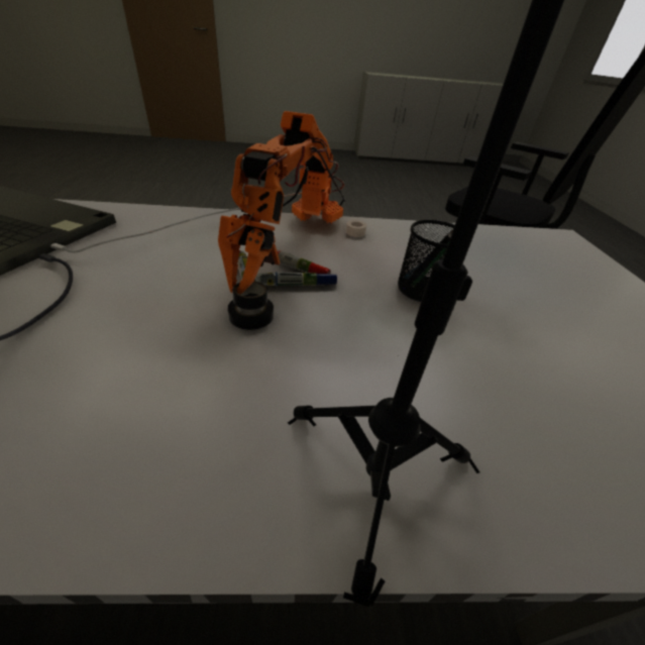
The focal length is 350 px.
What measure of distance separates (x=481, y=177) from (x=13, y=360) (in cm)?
50.8

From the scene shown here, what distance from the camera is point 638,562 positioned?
28.1 centimetres

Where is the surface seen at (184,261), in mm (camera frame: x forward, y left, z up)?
(609, 243, 105)

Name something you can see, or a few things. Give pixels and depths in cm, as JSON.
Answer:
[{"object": "black mesh pen holder", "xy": [417, 295], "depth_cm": 57.7}, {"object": "blue-capped marker", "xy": [273, 279], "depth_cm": 55.6}]

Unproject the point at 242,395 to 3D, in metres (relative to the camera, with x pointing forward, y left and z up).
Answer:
(0.386, 0.091, -0.083)

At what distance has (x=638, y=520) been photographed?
31.0cm

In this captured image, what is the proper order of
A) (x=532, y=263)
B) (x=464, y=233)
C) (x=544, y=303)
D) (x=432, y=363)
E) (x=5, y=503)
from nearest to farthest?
(x=464, y=233) < (x=5, y=503) < (x=432, y=363) < (x=544, y=303) < (x=532, y=263)

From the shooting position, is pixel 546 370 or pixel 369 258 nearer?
pixel 546 370

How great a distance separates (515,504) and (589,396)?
207 mm

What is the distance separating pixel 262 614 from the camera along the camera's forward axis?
78.2 cm

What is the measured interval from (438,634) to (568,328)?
0.775m

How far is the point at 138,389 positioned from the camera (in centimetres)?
38.1

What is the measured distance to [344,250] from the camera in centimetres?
69.0

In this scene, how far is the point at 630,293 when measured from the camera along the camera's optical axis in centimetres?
64.5

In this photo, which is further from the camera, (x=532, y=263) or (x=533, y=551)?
(x=532, y=263)

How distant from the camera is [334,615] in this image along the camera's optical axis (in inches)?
31.20

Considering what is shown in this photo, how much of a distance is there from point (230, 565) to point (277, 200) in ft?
1.280

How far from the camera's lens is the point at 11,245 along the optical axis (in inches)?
22.54
